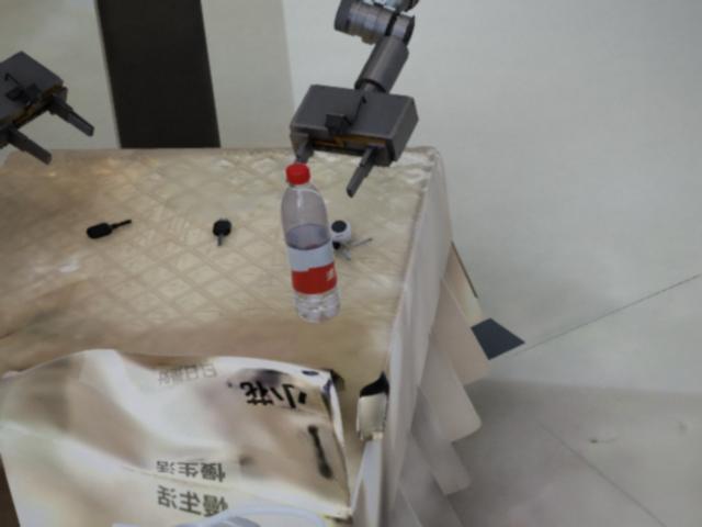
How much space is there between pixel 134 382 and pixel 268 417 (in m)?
0.174

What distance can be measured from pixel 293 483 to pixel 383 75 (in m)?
0.722

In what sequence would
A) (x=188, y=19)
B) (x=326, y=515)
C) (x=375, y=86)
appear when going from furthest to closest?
(x=188, y=19) → (x=375, y=86) → (x=326, y=515)

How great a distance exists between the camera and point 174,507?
2930mm

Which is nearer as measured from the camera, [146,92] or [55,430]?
[55,430]

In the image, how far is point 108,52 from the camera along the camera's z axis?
3.945 m

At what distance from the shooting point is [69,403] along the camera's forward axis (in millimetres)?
2997

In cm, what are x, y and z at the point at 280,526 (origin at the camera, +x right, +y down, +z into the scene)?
(-8.2, 30.4, 292.4)

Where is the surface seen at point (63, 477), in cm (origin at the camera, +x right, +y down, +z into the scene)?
(-33.8, 25.0, 295.8)

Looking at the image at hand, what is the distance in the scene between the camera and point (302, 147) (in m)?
3.367

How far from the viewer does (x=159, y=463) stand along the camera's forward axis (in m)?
2.937

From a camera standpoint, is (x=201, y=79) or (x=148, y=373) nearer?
(x=148, y=373)

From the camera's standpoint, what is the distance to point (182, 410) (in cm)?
303.4

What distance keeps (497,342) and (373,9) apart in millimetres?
737

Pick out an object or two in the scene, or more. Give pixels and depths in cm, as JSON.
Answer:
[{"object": "black car key", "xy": [92, 232], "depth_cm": 360.7}, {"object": "plastic water bottle", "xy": [307, 256], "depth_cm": 330.9}]

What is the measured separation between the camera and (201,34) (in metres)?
3.957

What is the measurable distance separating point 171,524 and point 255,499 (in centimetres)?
11.1

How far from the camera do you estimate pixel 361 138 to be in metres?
3.349
